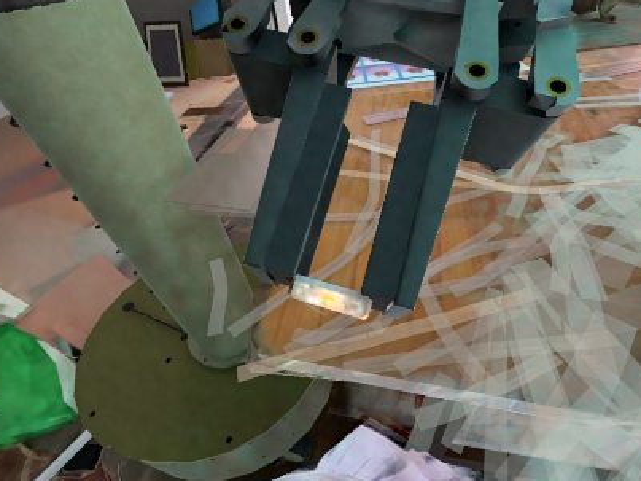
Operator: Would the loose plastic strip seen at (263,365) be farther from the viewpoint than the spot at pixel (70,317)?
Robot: nope
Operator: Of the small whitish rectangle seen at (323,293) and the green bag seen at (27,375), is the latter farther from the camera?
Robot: yep
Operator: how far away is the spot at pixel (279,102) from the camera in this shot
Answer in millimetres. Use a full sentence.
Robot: Seen from the camera, the spot at pixel (279,102) lies at a depth of 109 mm.
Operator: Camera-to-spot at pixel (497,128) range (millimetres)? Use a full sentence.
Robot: The spot at pixel (497,128) appears at a camera distance of 91 mm.
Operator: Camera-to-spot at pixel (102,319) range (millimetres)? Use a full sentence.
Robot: The spot at pixel (102,319) sits 818 mm from the camera.
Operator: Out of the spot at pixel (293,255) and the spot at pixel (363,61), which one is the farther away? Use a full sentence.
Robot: Of the spot at pixel (293,255) and the spot at pixel (363,61), the one sitting further away is the spot at pixel (363,61).
